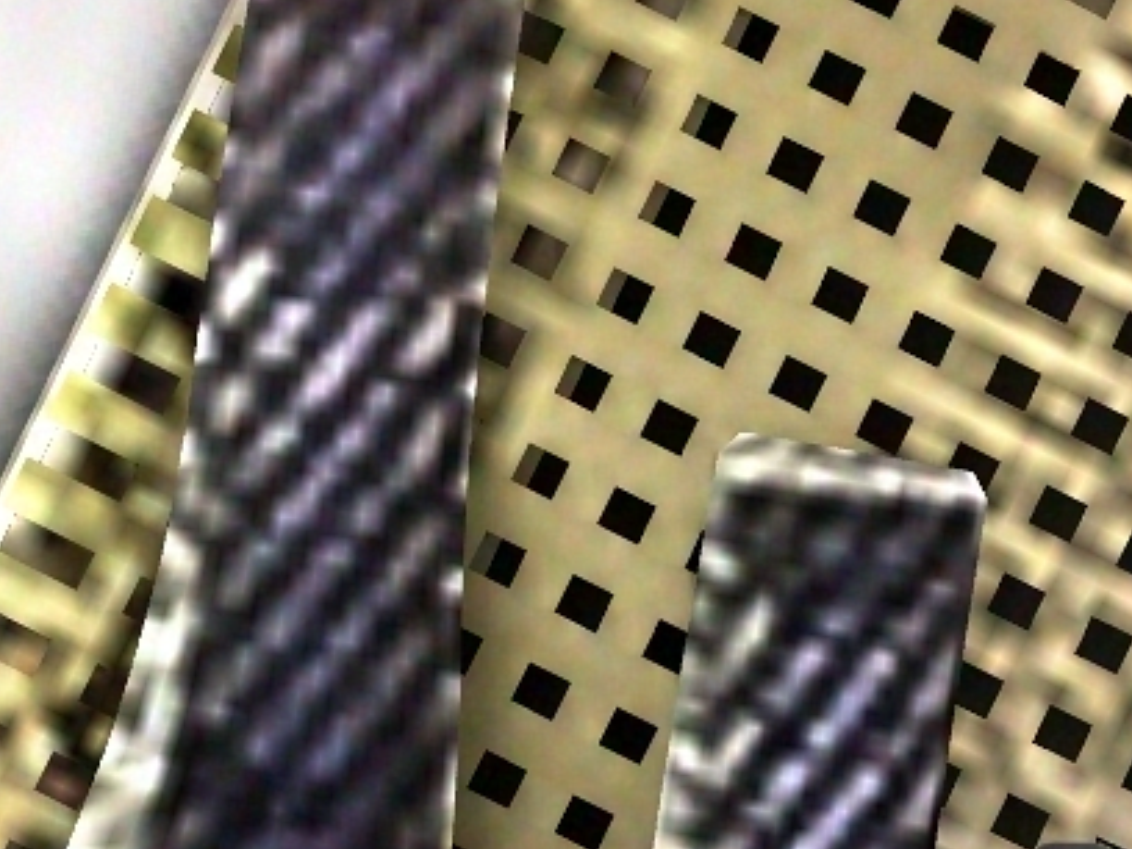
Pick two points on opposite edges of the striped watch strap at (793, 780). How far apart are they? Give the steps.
Physical size ≈ 2.0 cm
Edges: (665, 762), (940, 802)
Size in the image = √((940 - 665)² + (802 - 762)²) = 278 px
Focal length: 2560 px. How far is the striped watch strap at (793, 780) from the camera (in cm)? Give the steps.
Depth = focal length · physical size / size in the image = 2560 · 2.0 / 278 = 18.4 cm
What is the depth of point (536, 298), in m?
0.19
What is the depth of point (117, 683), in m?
0.19
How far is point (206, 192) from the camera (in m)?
0.19
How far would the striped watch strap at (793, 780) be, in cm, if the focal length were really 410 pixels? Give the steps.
Depth = focal length · physical size / size in the image = 410 · 2.0 / 278 = 2.9 cm
